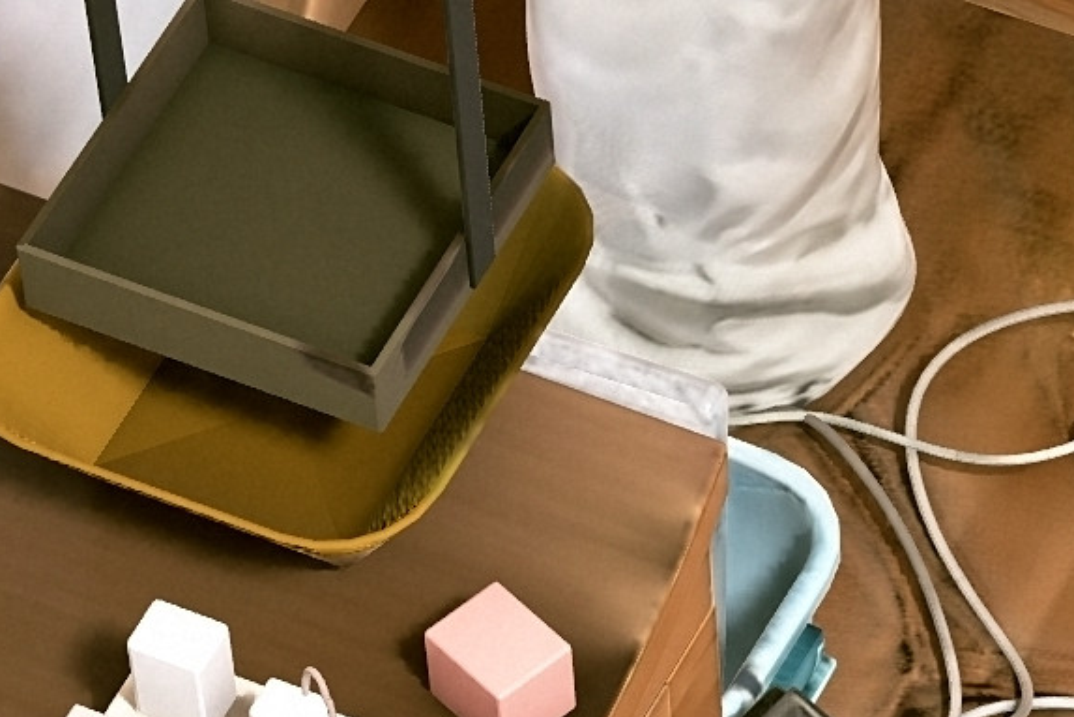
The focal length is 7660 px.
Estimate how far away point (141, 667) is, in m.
3.105
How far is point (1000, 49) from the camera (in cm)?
399.9
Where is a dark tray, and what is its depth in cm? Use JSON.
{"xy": [275, 128], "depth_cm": 325.7}
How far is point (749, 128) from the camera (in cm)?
365.8
